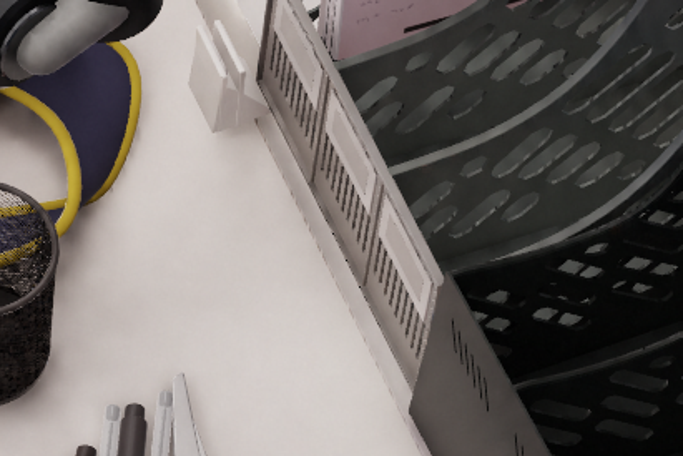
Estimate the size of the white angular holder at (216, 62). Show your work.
Actual span ≈ 6.3 cm
Opposite edges: (196, 31), (242, 124)
Span in pixels = √((242 − 196)² + (124 − 31)²) = 104 px
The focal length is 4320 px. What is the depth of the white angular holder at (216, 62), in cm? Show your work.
Distance = focal length × actual span ÷ span in pixels = 4320 × 6.3 ÷ 104 = 261.7 cm
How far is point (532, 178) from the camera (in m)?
2.40
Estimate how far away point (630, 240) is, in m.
2.34
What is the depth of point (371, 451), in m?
2.38
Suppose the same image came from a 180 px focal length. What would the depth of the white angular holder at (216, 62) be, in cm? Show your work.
Distance = focal length × actual span ÷ span in pixels = 180 × 6.3 ÷ 104 = 10.9 cm
